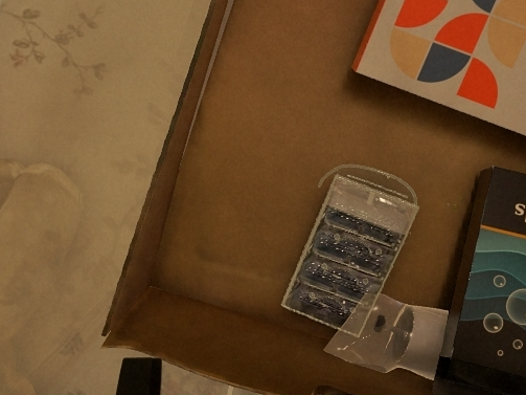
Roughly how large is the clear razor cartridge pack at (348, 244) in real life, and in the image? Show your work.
Actual size: about 8.9 cm
Endpoints: (316, 321), (380, 169)
Size in the image = sqrt((380 - 316)^2 + (321 - 169)^2) = 165 px
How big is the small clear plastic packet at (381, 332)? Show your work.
Actual size: about 4.9 cm
Endpoints: (344, 323), (441, 348)
Size in the image = sqrt((441 - 344)^2 + (348 - 323)^2) = 100 px
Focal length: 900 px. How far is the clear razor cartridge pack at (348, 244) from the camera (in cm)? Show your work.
Depth = focal length * actual size / size in the image = 900 * 8.9 / 165 = 48.5 cm
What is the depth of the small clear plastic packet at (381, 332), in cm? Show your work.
Depth = focal length * actual size / size in the image = 900 * 4.9 / 100 = 44.1 cm
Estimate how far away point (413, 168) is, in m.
0.47
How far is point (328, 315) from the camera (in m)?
0.48
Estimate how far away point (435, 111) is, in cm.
46.4
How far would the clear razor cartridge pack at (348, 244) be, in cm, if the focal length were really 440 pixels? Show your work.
Depth = focal length * actual size / size in the image = 440 * 8.9 / 165 = 23.7 cm
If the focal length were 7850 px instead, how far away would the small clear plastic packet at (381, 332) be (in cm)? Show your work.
Depth = focal length * actual size / size in the image = 7850 * 4.9 / 100 = 384.6 cm
